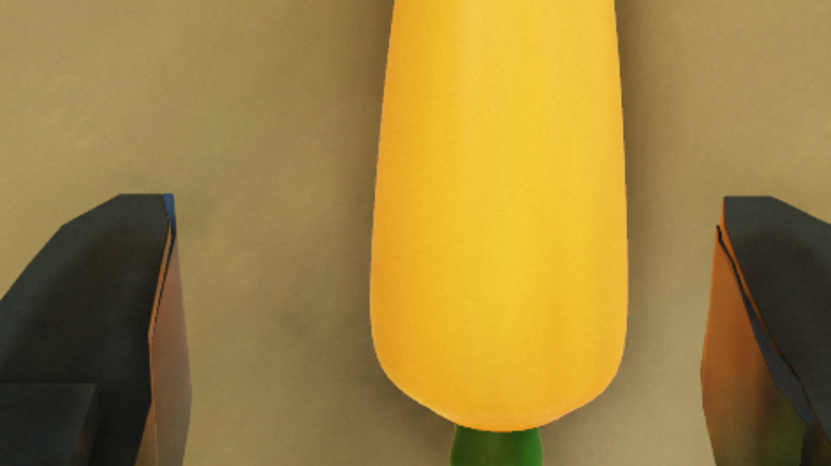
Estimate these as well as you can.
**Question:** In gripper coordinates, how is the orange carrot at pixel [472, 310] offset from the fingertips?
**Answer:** right: 0.1 inches, then down: 0.2 inches, then forward: 0.2 inches

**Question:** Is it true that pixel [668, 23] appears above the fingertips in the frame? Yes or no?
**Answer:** yes

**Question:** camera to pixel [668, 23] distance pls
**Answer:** approximately 7.2 inches

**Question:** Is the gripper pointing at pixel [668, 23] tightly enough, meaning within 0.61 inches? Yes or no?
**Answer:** no

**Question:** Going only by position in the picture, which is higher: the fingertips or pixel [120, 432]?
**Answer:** the fingertips

